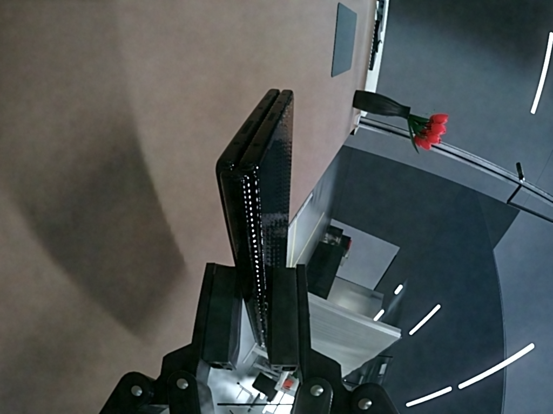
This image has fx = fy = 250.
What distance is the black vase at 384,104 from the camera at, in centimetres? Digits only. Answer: 73.4
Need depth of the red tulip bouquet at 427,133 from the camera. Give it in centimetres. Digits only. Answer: 71.2
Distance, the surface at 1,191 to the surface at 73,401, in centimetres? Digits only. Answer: 17.8
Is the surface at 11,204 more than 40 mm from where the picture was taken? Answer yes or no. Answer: Yes
